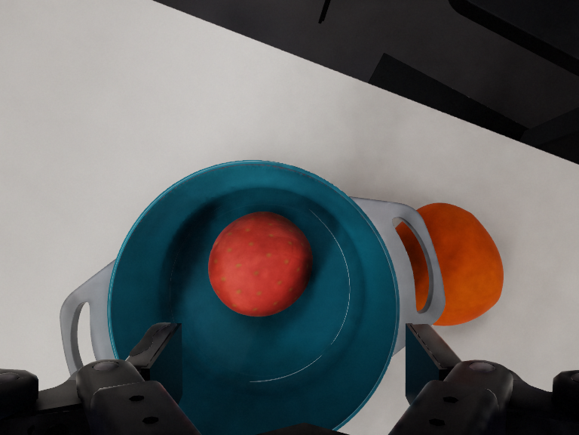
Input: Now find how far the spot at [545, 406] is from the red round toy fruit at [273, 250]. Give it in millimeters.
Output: About 154 millimeters apart.
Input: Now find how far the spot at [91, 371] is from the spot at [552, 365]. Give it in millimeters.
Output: About 262 millimeters apart.
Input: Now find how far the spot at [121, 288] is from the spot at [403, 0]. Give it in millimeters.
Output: About 1000 millimeters apart.
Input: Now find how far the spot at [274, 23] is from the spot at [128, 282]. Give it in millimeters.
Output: About 931 millimeters apart.
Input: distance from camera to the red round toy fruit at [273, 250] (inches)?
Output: Depth: 10.1 inches.
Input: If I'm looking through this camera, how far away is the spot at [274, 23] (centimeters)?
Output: The spot at [274, 23] sits about 108.9 centimeters away.
